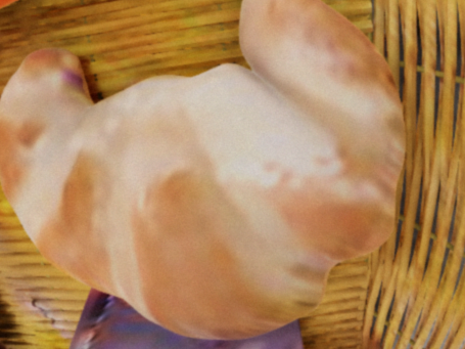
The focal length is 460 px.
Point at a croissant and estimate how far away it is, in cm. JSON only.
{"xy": [248, 159], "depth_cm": 9.2}
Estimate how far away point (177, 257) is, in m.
0.089
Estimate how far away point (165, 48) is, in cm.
12.1
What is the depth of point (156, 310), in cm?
9.5
